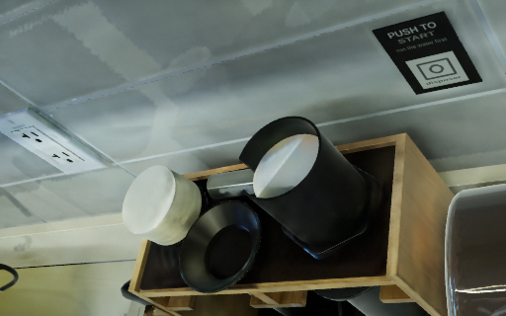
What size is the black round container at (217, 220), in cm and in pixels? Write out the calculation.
Real span ≈ 8.0 cm
Edges: (185, 282), (255, 212)
Span in pixels = sqrt((255 - 185)^2 + (282 - 212)^2) = 99 px
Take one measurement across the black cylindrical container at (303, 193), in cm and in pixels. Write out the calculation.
Real span ≈ 6.5 cm
Edges: (278, 222), (340, 153)
Span in pixels = sqrt((340 - 278)^2 + (222 - 153)^2) = 93 px
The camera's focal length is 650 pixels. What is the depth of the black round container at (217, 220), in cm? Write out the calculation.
Distance from the camera = focal length * real span / span in pixels = 650 * 8.0 / 99 = 52.5 cm
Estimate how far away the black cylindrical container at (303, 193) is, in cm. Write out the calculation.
Distance from the camera = focal length * real span / span in pixels = 650 * 6.5 / 93 = 45.4 cm
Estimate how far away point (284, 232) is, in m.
0.517
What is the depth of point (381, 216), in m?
0.472
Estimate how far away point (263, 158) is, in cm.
48.2
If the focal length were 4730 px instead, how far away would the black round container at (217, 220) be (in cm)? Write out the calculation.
Distance from the camera = focal length * real span / span in pixels = 4730 * 8.0 / 99 = 382.2 cm
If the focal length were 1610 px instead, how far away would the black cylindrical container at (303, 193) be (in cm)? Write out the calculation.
Distance from the camera = focal length * real span / span in pixels = 1610 * 6.5 / 93 = 112.5 cm
